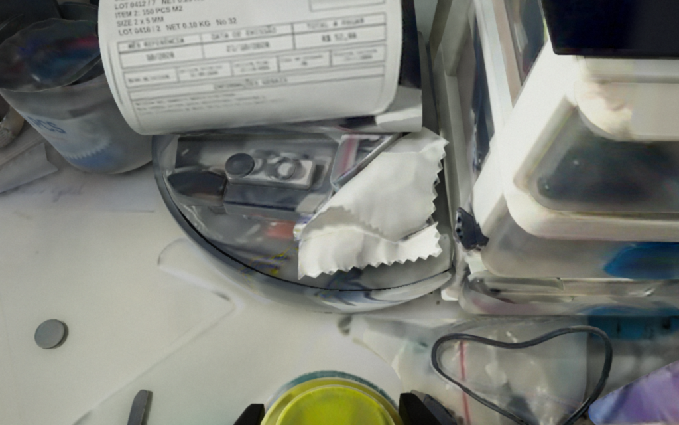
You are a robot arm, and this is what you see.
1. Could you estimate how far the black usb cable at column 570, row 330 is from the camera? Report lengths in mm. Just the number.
229
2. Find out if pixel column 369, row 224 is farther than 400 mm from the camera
nope
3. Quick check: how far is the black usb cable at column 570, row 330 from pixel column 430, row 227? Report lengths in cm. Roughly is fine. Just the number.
8
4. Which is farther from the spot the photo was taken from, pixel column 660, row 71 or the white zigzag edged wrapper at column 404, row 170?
white zigzag edged wrapper at column 404, row 170
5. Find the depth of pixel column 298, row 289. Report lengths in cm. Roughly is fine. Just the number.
23
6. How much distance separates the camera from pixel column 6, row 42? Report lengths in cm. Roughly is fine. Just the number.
23
